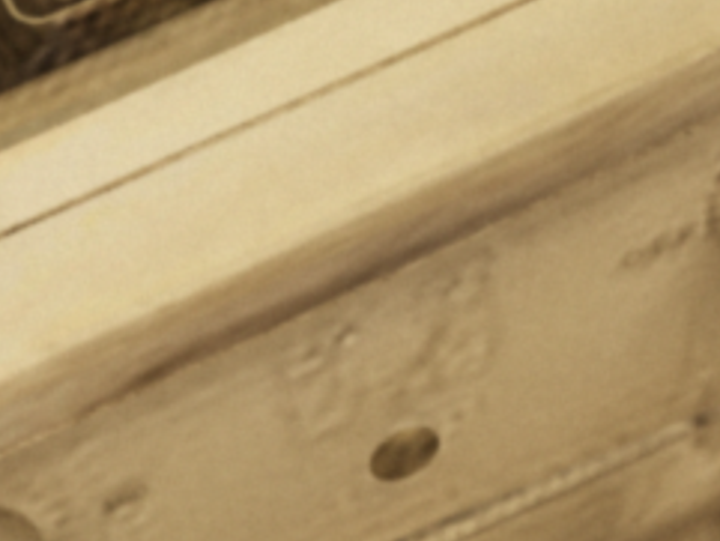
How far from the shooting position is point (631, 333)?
76.2cm

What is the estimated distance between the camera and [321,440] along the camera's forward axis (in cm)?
74.6

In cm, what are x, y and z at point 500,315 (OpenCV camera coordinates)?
(2.6, 0.8, 74.1)

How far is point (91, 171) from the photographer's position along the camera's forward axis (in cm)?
69.9

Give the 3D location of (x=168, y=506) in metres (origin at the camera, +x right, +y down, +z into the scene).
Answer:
(-0.036, 0.044, 0.741)

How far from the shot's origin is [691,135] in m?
0.726

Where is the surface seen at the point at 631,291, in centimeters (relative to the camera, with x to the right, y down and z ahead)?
(5.1, 0.4, 75.3)

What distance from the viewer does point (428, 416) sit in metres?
0.755

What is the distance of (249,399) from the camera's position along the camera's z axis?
72.7 cm

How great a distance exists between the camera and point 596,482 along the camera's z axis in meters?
0.790

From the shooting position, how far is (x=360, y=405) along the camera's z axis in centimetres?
74.3

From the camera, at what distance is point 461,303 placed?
73.3cm
